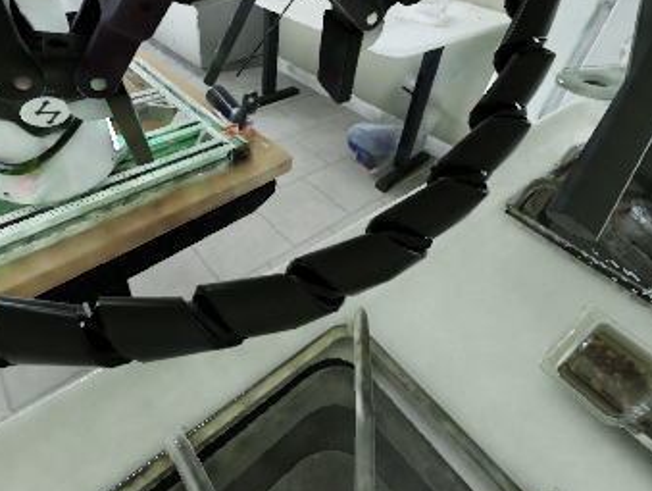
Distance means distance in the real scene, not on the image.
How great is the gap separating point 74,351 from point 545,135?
47.9 cm

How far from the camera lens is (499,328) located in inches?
10.24

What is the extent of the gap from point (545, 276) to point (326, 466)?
19.2cm

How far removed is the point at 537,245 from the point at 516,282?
0.159 ft

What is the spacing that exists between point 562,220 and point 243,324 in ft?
0.148

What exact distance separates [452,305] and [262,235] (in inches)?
50.82

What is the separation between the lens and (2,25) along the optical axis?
0.270ft

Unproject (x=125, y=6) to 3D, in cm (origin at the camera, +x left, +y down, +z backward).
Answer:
(5.3, -6.3, -8.9)

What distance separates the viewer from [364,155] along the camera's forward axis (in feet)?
5.831

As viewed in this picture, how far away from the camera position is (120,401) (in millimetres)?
191

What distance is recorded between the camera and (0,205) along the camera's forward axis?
45.1 centimetres

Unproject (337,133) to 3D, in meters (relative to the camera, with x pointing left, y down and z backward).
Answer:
(-0.049, -0.643, -2.084)

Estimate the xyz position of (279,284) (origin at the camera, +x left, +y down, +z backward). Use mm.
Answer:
(8, 5, -62)

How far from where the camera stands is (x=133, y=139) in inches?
5.26

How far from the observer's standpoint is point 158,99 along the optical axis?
643 millimetres

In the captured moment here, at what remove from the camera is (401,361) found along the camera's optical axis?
0.235m

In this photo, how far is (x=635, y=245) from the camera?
351 mm
